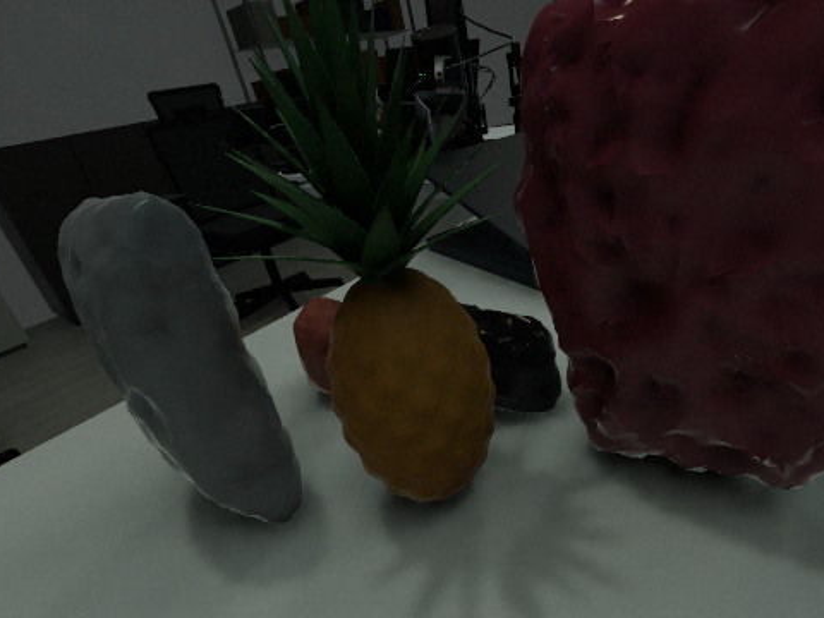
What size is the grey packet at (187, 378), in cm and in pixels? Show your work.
True size ~ 15.6 cm
Opposite edges: (105, 199), (251, 516)
Size in the image = sqrt((251 - 105)**2 + (516 - 199)**2) = 349 px
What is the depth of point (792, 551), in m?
0.196
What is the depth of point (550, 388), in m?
0.292
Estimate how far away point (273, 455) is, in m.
0.240
